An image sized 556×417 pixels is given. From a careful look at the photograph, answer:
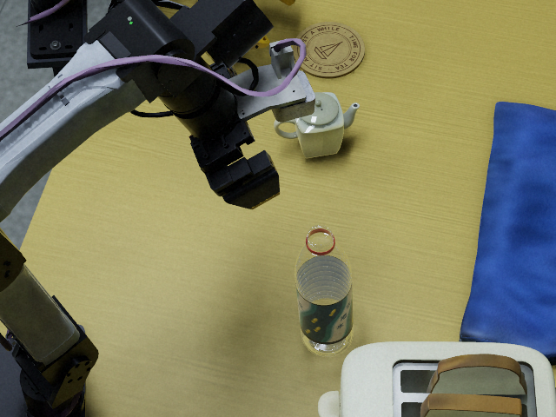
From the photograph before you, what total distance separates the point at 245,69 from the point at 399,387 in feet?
1.992

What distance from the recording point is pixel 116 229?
6.152ft

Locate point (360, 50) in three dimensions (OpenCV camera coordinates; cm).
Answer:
(11.1, -21.1, 202.8)

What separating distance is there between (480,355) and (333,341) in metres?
0.256

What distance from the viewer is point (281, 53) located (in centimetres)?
149.7

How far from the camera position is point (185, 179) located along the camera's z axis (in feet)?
6.291

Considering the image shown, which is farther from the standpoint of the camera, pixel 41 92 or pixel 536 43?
pixel 536 43

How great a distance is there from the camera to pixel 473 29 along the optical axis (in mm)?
2053

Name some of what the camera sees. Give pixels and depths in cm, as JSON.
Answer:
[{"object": "bread slice", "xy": [508, 381], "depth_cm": 153.9}, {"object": "white square teapot", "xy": [307, 136], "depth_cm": 188.1}, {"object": "water bottle", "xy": [334, 329], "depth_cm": 171.1}, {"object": "round coaster", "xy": [333, 59], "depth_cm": 202.0}]

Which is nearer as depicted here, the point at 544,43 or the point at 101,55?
the point at 101,55

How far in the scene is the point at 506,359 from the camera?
59.92 inches

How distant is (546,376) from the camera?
1.566 meters

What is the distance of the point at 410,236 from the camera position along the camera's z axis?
6.115 ft

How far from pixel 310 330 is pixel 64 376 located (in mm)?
286

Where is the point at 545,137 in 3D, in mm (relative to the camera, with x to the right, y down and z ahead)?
(338, -90, 1920)

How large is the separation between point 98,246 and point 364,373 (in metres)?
0.443

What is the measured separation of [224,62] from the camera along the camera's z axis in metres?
1.439

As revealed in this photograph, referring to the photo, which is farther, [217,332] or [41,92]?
[217,332]
